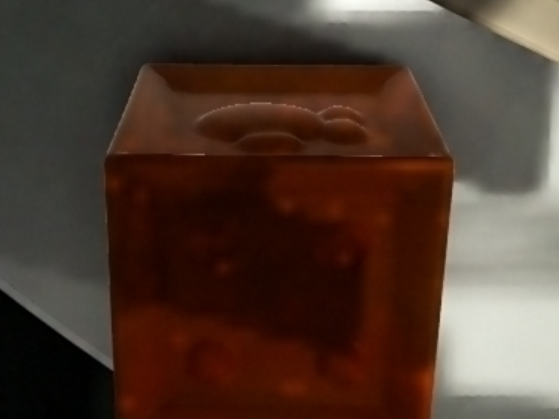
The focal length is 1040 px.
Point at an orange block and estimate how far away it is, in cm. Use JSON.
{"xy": [317, 311], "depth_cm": 17.1}
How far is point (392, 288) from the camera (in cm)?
16.9
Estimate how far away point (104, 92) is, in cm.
21.0
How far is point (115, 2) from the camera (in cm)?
20.3
